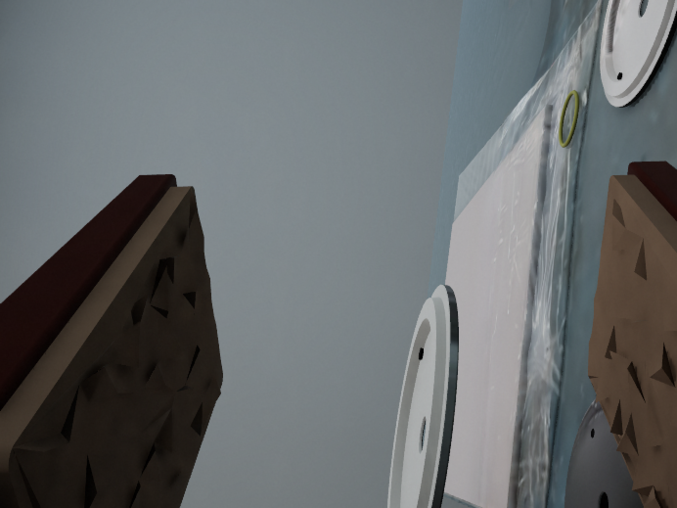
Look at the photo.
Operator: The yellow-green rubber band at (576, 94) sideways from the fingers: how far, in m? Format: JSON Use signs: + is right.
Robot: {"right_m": 0.11}
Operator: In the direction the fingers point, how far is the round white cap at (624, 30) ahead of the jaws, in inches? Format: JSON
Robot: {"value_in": 12}
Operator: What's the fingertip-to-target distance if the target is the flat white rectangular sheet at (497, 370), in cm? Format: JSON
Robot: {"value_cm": 45}
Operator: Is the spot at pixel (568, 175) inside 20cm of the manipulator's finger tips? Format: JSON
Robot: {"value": false}
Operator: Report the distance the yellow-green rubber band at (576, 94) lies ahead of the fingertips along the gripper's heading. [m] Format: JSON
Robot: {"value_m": 0.36}
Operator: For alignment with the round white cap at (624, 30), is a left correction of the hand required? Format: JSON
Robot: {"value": false}
